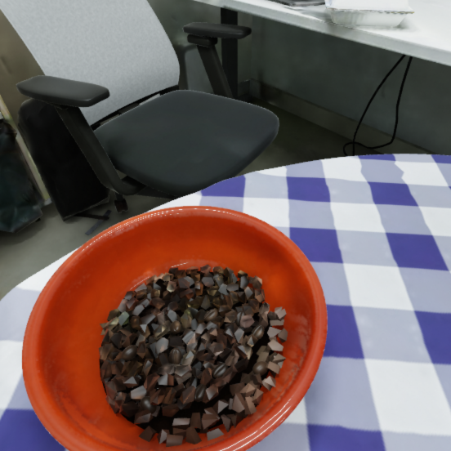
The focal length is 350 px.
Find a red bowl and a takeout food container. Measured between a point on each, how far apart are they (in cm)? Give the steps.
Red bowl: at (90, 423), depth: about 17.2 cm
Takeout food container: at (355, 10), depth: about 81.7 cm
Difference across the image: about 64.8 cm
Depth difference = 81.7 - 17.2 = 64.5 cm
Total distance = sqrt(difference across the image^2 + depth difference^2) = sqrt(64.8^2 + 64.5^2) = 91.4 cm
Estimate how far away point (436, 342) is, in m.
0.243
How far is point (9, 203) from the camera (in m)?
1.168
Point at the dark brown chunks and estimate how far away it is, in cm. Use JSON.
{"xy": [216, 292], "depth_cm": 25.6}
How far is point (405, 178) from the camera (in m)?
0.391
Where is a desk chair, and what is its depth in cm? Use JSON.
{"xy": [64, 19], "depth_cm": 96.9}
